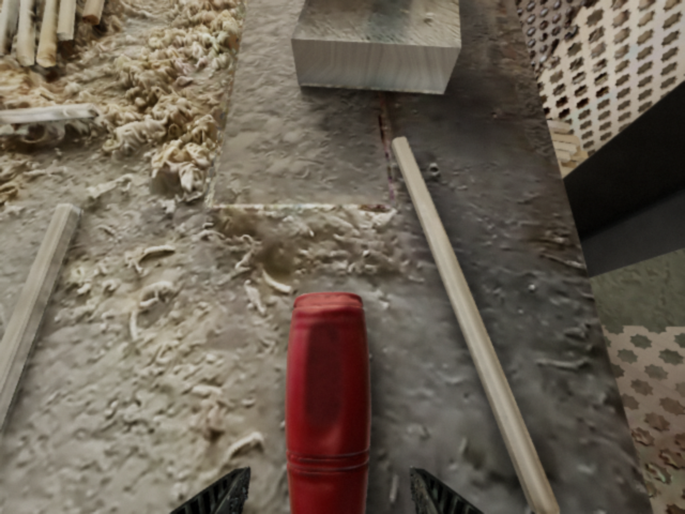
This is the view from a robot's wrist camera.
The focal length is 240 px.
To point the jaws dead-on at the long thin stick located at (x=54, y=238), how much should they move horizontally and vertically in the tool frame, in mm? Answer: left: 164, then up: 84
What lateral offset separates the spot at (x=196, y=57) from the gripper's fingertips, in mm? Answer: left: 125
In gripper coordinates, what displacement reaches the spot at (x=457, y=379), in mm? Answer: right: 61, then up: 16, then forward: 25
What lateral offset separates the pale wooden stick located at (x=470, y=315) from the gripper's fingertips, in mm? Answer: right: 69
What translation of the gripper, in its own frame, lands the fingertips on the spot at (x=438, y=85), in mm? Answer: right: 80, then up: 200, then forward: 122
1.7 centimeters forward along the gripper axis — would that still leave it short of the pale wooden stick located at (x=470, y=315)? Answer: yes
